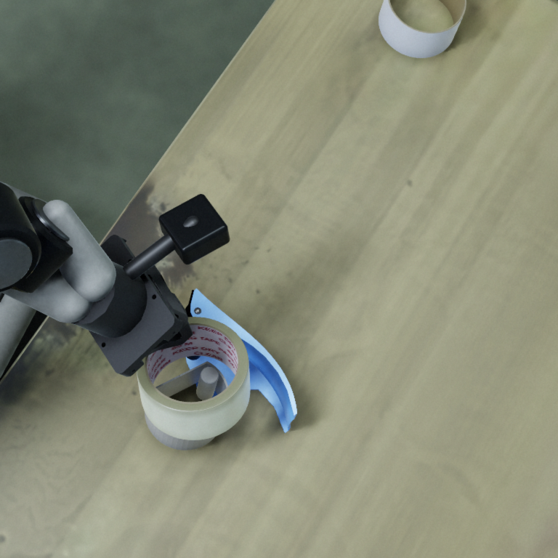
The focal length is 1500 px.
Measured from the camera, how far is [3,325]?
1978 millimetres

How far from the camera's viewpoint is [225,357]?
4.235 ft

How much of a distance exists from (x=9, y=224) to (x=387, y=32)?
59.3cm

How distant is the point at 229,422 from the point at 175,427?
46 mm

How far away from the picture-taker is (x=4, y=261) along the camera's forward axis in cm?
104.7

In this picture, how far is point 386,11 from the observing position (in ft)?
4.890

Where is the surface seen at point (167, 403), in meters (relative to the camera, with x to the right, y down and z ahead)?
(-0.091, 0.102, 1.223)

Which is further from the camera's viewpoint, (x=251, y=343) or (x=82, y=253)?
(x=251, y=343)

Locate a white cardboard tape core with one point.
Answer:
[396, 38]

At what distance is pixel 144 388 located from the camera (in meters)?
1.232

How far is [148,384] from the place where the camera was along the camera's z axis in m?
1.233

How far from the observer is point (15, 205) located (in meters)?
1.060

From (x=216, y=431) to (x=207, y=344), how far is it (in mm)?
80

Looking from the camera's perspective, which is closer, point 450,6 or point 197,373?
point 197,373

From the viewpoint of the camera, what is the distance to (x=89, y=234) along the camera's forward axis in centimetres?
112.7

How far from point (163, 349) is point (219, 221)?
162 mm

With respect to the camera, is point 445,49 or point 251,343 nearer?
point 251,343

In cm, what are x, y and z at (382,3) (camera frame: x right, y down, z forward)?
(10.5, -27.9, 152.0)
